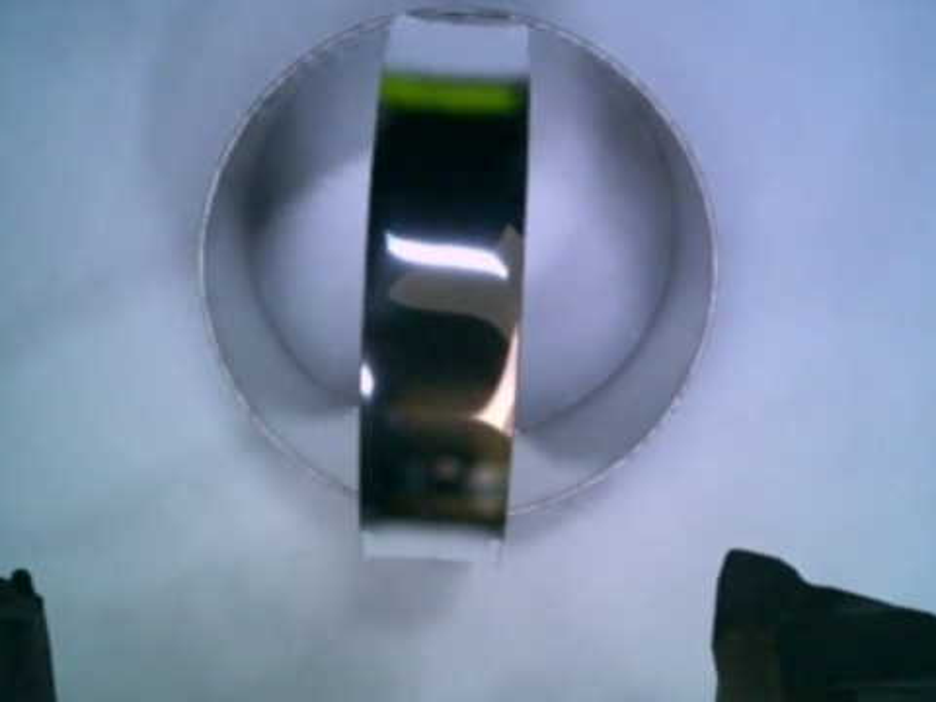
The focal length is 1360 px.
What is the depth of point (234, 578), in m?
0.213
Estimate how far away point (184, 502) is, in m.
0.210
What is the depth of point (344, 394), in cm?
20.6
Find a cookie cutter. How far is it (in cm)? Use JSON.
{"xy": [426, 240], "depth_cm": 12.5}
